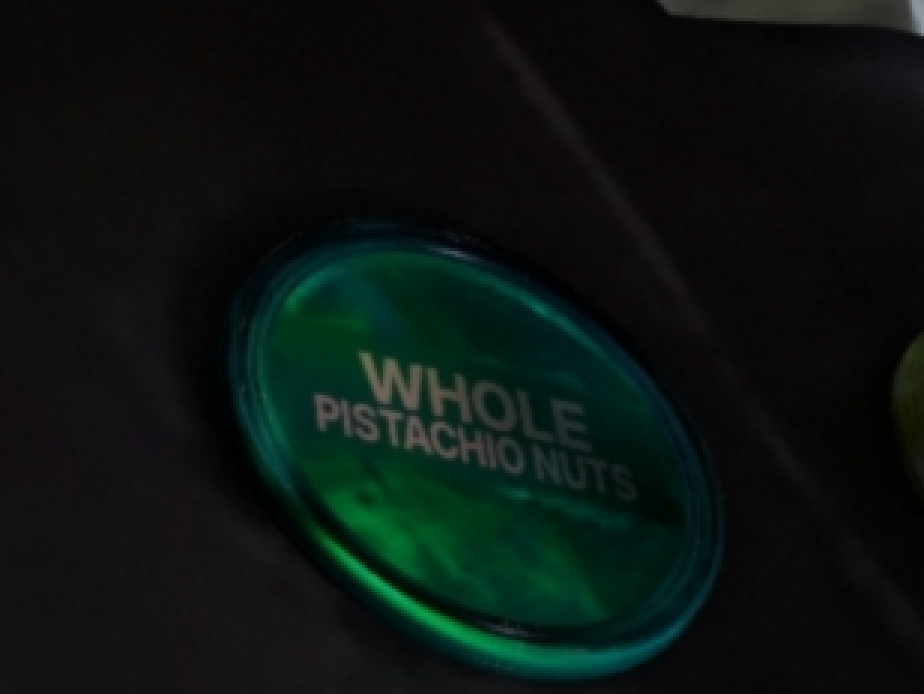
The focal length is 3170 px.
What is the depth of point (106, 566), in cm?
45.8
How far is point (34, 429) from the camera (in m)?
0.469
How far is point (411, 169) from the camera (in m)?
0.553
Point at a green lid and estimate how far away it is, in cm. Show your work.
Pixel: (494, 513)
Edge pixels: (246, 281), (693, 617)
Apparent size = √((693 - 246)² + (617 - 281)²) = 559 px
True size ≈ 8.9 cm
Depth = focal length · true size / apparent size = 3170 · 8.9 / 559 = 50.5 cm
